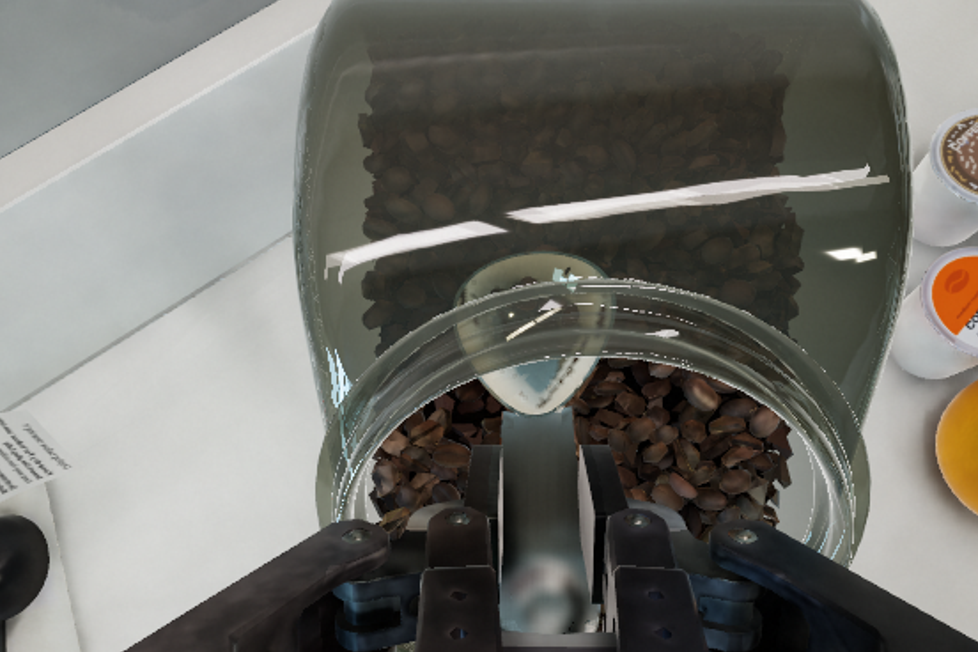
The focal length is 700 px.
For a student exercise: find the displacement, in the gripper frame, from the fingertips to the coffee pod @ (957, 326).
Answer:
16.8 centimetres to the right, 1.5 centimetres up, 10.7 centimetres forward
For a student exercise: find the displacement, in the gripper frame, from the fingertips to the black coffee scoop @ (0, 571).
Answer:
22.1 centimetres to the left, 8.5 centimetres down, 8.9 centimetres forward
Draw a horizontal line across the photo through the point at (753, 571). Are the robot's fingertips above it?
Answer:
yes
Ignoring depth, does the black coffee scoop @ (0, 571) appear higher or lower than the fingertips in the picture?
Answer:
lower
